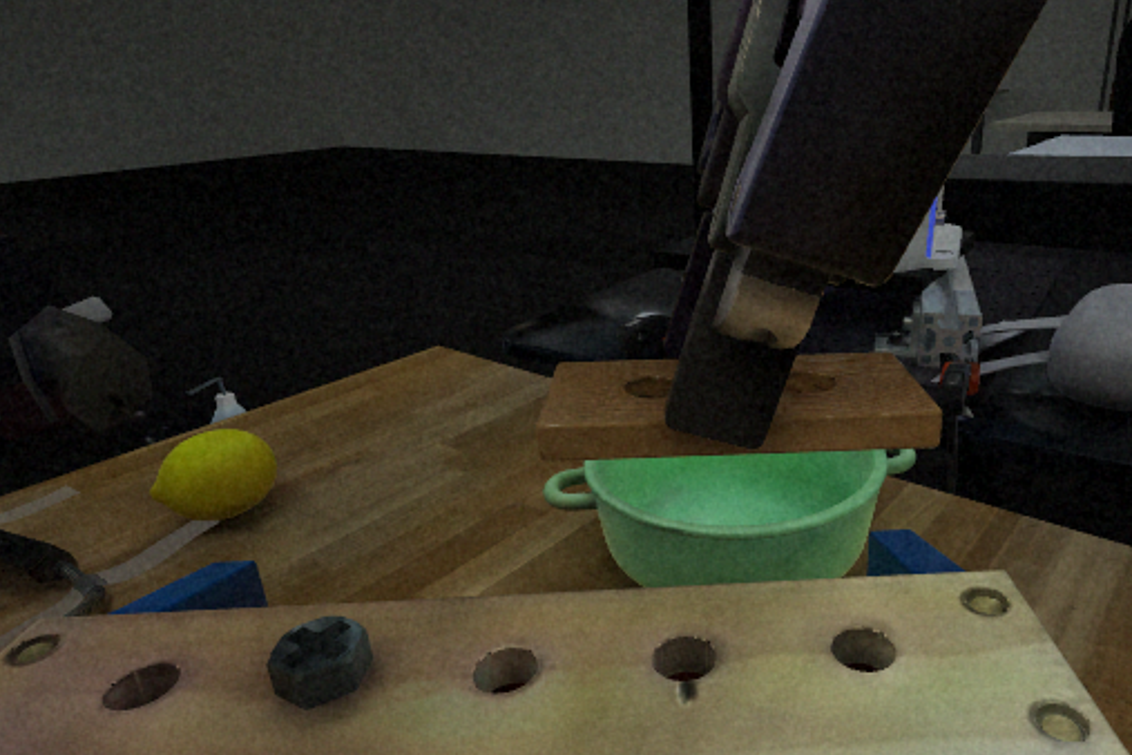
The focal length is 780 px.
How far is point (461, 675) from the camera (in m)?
0.173
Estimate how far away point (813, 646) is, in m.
0.177
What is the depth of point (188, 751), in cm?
15.6
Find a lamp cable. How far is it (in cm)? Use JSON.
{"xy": [23, 564], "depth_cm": 40.8}
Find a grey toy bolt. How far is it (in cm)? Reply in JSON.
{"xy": [336, 651], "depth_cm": 17.2}
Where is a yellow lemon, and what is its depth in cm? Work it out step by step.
Pixel: (199, 467)
Edge pixels: (213, 431), (213, 520)
Apparent size = 520 - 431 = 89 px
Real size ≈ 5.1 cm
Distance = focal length × real size / apparent size = 780 × 5.1 / 89 = 44.7 cm
